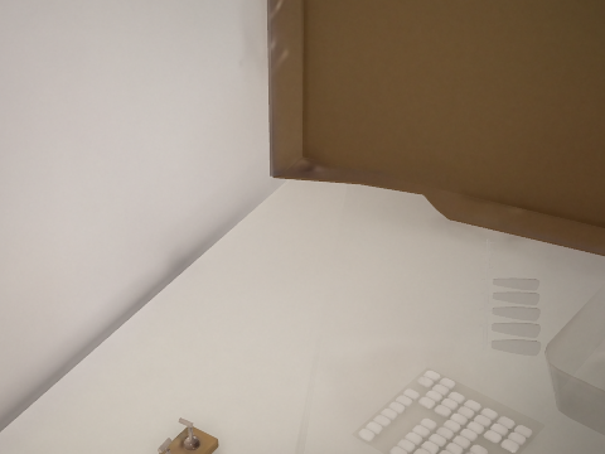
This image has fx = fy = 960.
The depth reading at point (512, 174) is 30.2 inches.
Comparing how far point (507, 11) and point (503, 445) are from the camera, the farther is point (507, 11).
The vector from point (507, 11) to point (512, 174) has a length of 5.1 inches.
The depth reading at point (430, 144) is 31.2 inches.
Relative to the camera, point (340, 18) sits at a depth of 31.0 inches.
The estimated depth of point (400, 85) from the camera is 30.9 inches.
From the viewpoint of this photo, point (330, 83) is 32.2 inches away.
